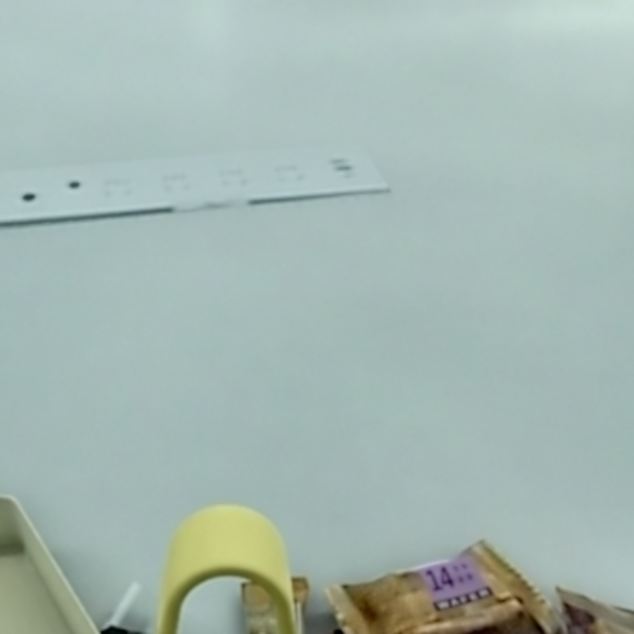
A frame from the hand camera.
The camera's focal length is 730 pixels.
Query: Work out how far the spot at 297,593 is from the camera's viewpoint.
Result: 29.7 centimetres
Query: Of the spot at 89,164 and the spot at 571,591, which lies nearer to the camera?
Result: The spot at 571,591
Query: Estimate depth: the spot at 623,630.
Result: 30.1 centimetres
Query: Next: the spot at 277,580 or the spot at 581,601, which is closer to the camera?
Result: The spot at 277,580
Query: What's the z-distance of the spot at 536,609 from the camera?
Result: 31.5 centimetres
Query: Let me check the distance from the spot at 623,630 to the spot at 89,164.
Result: 43.2 centimetres
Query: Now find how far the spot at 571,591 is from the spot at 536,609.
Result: 1.5 centimetres
